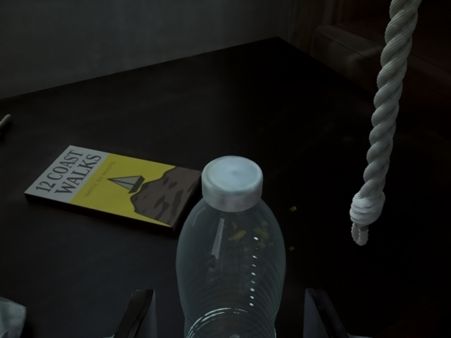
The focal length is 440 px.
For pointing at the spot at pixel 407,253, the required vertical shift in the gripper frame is down.
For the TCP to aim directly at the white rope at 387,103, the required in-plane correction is 3.1 inches to the right and 2.8 inches up.
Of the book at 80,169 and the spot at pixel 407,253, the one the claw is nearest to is the spot at pixel 407,253.
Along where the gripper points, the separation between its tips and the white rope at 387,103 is 2.8 inches.
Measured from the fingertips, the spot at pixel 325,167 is 15.7 inches away.
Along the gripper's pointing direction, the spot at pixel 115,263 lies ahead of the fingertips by 9.9 inches.
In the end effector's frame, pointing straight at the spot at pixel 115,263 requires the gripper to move down.
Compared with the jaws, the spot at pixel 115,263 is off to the left.
